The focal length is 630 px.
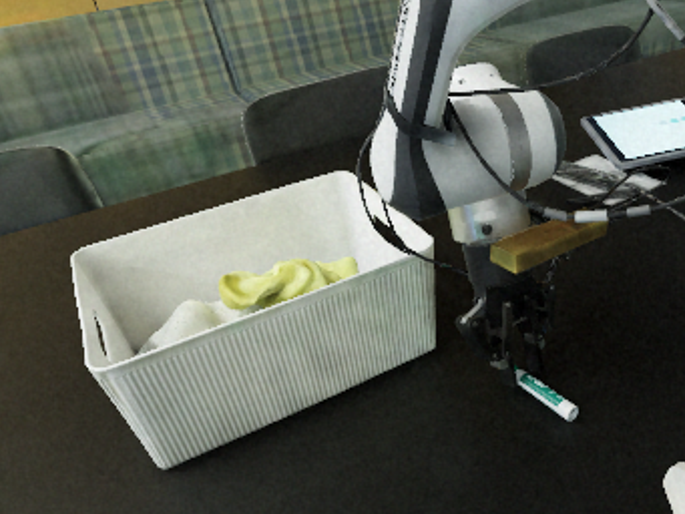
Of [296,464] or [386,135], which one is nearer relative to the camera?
[386,135]

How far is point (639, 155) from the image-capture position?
112.6 centimetres

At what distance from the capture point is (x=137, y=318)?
949mm

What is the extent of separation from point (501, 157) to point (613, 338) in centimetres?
36.8

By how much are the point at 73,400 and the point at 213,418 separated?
262mm

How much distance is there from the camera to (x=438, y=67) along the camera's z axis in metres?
0.459

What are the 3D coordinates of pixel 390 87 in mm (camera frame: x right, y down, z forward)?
(43, -136, 511)

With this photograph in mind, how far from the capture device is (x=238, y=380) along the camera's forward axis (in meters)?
0.717

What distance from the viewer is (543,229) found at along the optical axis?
0.620m

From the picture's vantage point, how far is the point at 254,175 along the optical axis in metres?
1.495

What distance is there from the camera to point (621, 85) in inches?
64.62

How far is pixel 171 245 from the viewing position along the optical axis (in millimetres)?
929

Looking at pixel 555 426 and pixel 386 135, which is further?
pixel 555 426

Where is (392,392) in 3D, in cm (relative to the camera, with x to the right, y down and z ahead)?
(6.8, 16.7, 77.3)

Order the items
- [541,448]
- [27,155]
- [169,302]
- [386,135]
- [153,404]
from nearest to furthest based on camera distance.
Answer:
[386,135], [541,448], [153,404], [169,302], [27,155]

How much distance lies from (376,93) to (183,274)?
875 mm

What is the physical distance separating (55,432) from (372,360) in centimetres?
39.5
